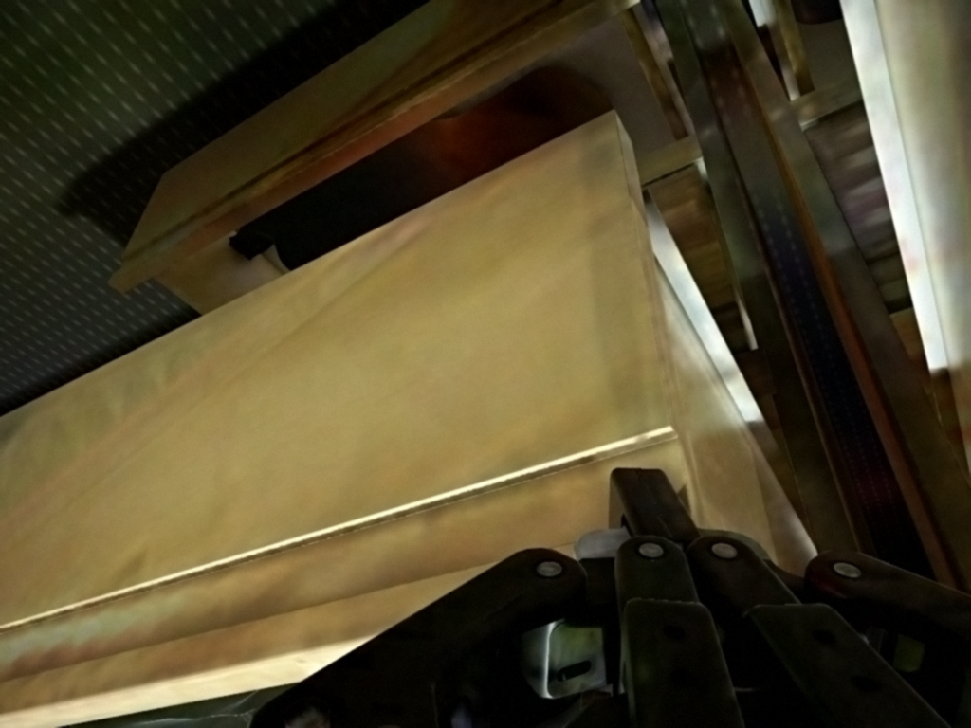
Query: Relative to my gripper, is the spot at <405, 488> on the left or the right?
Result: left
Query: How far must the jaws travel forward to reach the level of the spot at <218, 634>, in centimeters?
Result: approx. 4.8 centimeters
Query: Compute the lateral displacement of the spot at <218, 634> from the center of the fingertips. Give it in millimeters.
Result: 124 millimeters left
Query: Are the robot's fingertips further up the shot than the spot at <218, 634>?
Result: yes
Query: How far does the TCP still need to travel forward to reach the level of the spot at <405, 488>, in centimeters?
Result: approx. 5.4 centimeters
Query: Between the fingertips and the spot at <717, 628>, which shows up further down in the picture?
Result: the spot at <717, 628>
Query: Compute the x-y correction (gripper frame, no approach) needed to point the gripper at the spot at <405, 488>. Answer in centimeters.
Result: 6.1 centimeters left, 2.0 centimeters down
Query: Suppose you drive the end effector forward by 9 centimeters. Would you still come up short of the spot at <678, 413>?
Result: no
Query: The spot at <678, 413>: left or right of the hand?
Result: right
